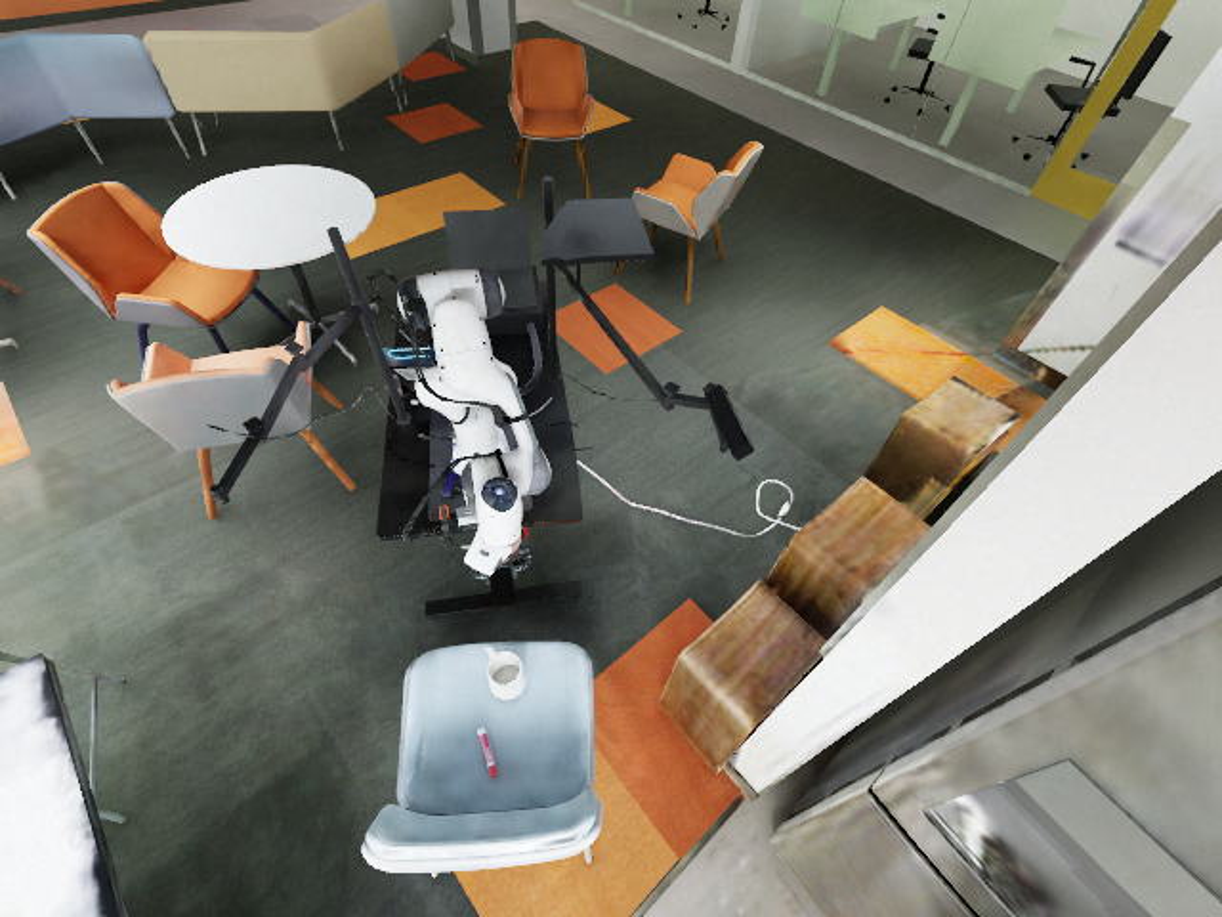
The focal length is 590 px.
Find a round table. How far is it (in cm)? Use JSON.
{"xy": [294, 253], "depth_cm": 253.7}
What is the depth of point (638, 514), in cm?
267.9
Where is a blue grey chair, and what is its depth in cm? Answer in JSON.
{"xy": [558, 789], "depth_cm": 143.4}
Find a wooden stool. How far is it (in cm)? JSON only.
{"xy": [940, 444], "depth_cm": 243.3}
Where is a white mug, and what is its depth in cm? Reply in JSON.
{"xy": [510, 686], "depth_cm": 149.6}
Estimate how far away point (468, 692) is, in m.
1.559
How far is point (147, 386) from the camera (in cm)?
186.9
